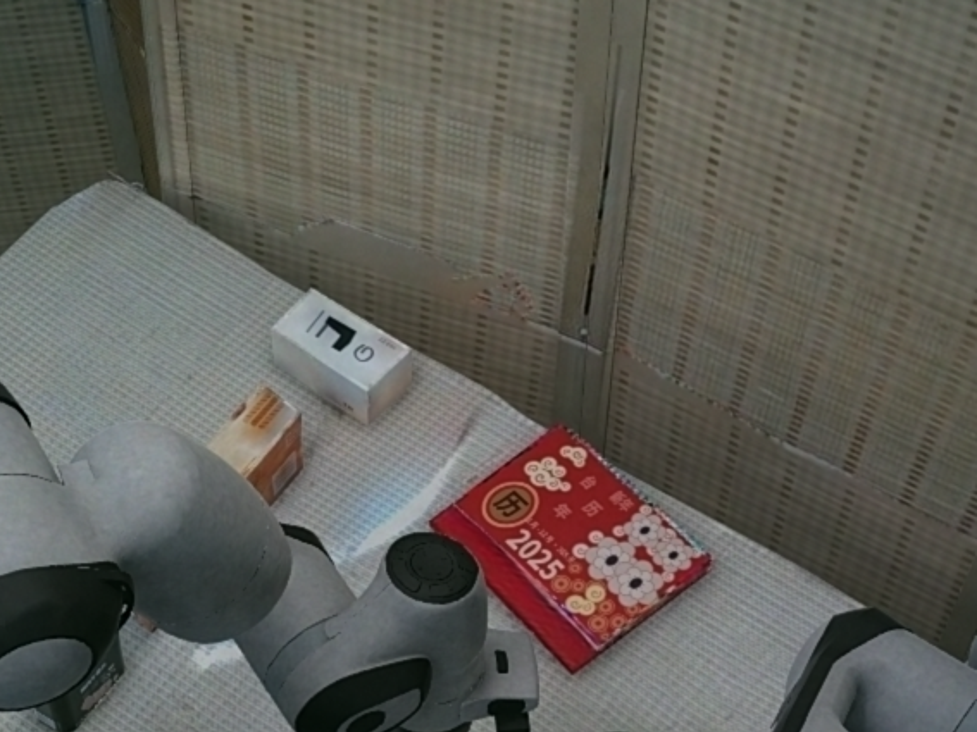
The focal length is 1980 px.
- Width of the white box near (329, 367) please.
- I'd put it at 0.09 metres.
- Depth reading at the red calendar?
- Approximately 1.90 metres.
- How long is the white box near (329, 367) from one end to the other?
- Around 0.14 metres long.
